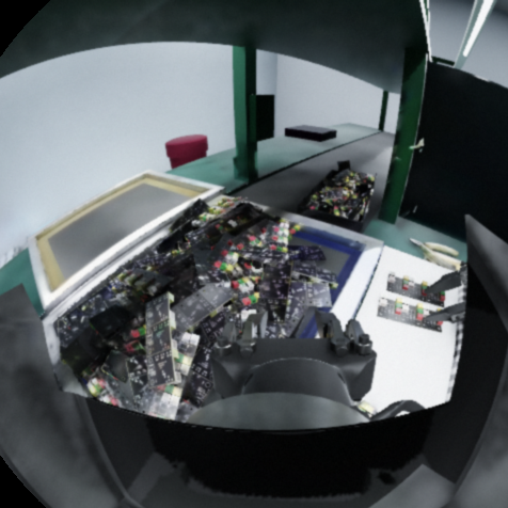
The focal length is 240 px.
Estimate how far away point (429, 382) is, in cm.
22.6
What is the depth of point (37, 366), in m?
0.010
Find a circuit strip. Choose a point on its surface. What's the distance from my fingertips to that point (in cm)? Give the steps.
Where the fingertips would meet: pixel (291, 313), depth ≈ 23.6 cm
Circuit strip: pixel (276, 312), depth ≈ 29.3 cm
Ahead = object depth - fingertip depth = 29.3 - 23.6 = 5.7 cm
Right of the fingertips ≈ -1.6 cm
Down from the fingertips ≈ 1.2 cm
Distance = sqrt(ahead^2 + right^2 + down^2) = sqrt(5.7^2 + (-1.6)^2 + 1.2^2) = 6.0 cm
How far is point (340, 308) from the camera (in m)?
0.307
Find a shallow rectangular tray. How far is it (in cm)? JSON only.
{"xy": [65, 252], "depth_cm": 40.6}
